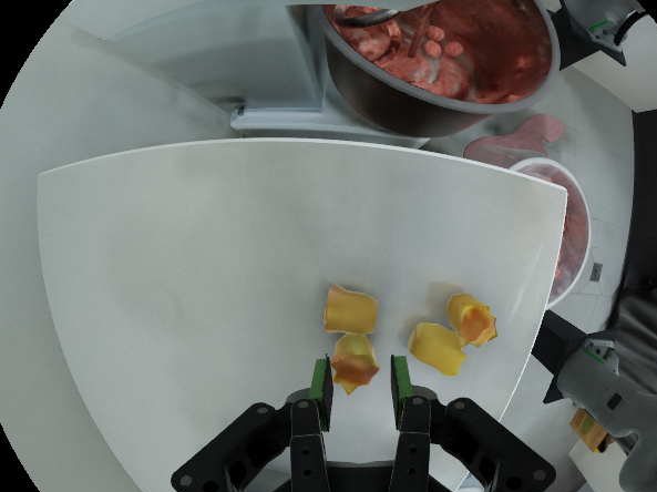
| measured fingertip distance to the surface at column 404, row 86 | 35.2cm. |
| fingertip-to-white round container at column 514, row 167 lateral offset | Right: 25.4cm. |
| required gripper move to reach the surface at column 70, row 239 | Left: 31.4cm, up: 8.3cm and forward: 3.3cm. |
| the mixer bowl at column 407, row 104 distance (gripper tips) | 41.0cm. |
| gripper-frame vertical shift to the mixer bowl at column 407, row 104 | Up: 26.2cm. |
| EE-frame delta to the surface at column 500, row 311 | Right: 11.0cm, up: 1.6cm and forward: 4.3cm. |
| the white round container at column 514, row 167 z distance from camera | 36.6cm. |
